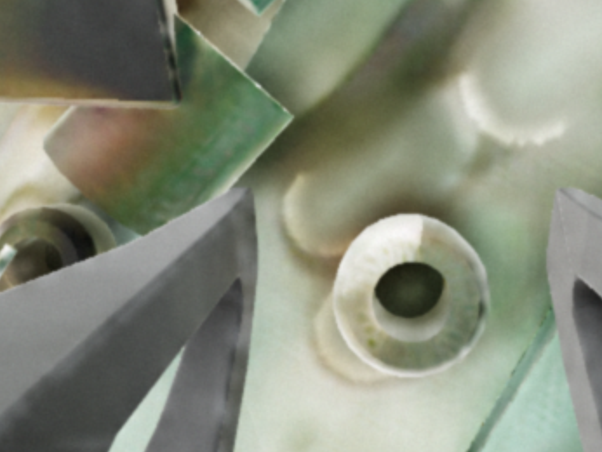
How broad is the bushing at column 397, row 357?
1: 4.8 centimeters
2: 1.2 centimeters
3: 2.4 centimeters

3

